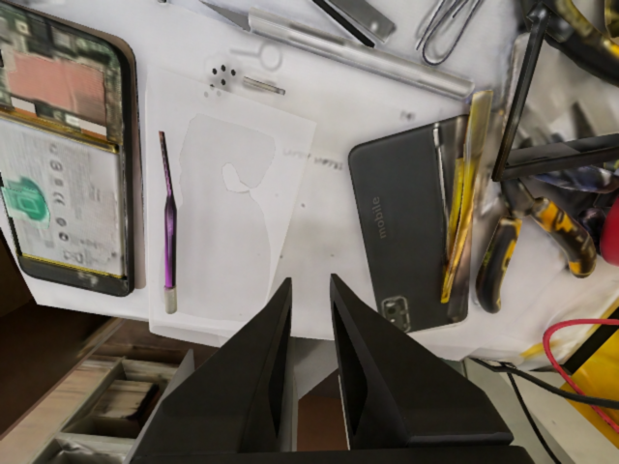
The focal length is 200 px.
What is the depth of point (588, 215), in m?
0.133
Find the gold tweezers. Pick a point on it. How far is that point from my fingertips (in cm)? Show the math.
Where the fingertips would meet: pixel (310, 285), depth ≈ 11.4 cm
Gold tweezers: pixel (483, 105), depth ≈ 10.5 cm
Forward = object depth - fingertip depth = 10.5 - 11.4 = -0.9 cm
Right of the fingertips ≈ 9.2 cm
Down from the fingertips ≈ -9.7 cm
Total distance = √(forward² + right² + down²) = √((-0.9)² + 9.2² + (-9.7)²) = 13.4 cm
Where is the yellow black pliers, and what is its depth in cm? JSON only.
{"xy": [519, 195], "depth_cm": 12.6}
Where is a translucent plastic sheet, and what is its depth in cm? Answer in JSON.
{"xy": [243, 152], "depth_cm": 11.0}
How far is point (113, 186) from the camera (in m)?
0.120
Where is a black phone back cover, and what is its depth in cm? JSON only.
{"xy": [392, 219], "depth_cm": 13.5}
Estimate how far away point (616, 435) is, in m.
0.158
